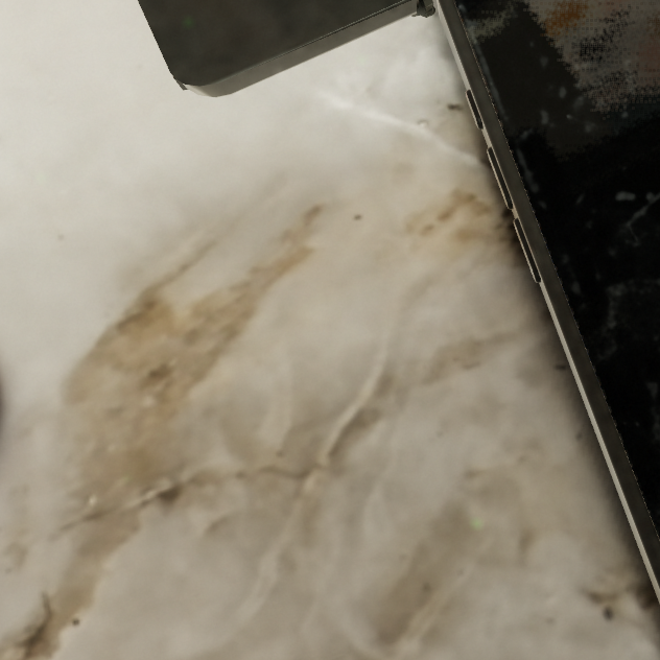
From the viewpoint of this shot, is the point at (x=37, y=556) under 98 millimeters away?
A: Yes
B: No
=> B
What is the distance between the point at (x=37, y=556) and the point at (x=372, y=364), measured point to point?
A: 65 millimeters
B: 113 millimeters
=> A
What's the z-distance of the black phone case at (x=482, y=99) from the camera?
A: 372 millimeters
B: 175 millimeters
=> B
Say the depth of the point at (x=96, y=120).
A: 195 millimeters
B: 135 millimeters
=> A
